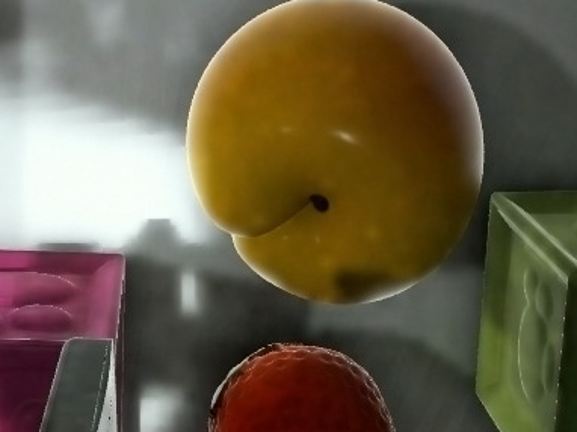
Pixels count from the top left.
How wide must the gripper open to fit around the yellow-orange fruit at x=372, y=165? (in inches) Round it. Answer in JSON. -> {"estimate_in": 2}
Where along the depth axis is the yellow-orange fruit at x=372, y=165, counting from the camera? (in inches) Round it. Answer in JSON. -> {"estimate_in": 8}
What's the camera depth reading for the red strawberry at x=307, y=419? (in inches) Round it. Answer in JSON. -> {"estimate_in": 9}
